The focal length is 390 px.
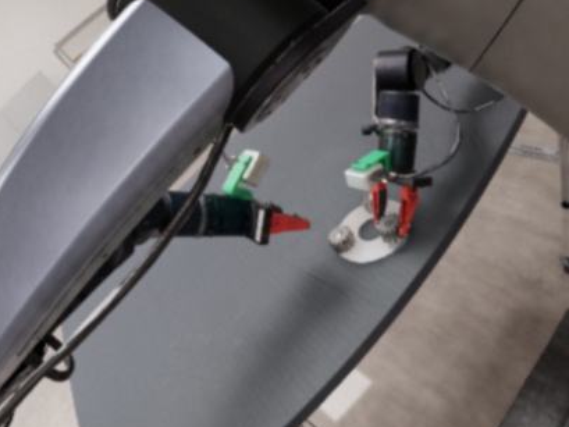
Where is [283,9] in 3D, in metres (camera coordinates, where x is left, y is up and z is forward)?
(-0.003, 0.097, 0.169)

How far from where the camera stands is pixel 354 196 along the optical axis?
74.5 centimetres

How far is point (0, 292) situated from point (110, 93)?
0.430ft

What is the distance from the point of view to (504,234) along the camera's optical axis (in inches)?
59.21

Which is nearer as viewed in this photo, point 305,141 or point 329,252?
point 329,252

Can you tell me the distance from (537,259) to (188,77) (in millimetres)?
1595

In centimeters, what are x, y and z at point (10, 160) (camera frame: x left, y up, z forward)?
(14.6, 3.2, 17.2)

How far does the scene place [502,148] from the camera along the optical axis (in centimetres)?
63.2

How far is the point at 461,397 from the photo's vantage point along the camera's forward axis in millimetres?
1148

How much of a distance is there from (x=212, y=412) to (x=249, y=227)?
301 millimetres

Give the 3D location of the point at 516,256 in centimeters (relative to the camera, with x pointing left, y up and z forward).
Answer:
(-95.8, -15.2, 140.1)

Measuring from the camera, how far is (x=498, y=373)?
113.3 cm

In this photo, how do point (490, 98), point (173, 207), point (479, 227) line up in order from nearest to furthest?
point (173, 207) < point (490, 98) < point (479, 227)

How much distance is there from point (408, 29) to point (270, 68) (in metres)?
0.147

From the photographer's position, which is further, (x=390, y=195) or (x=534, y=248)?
(x=534, y=248)

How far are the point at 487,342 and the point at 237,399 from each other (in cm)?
108.4

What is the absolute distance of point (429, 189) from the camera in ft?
2.136

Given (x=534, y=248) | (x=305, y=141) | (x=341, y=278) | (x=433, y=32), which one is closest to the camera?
(x=433, y=32)

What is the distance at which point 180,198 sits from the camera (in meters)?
0.456

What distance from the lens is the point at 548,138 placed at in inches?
66.58

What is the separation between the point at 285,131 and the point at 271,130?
0.240ft

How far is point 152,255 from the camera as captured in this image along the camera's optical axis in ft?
0.634

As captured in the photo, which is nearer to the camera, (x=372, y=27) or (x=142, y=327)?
(x=142, y=327)
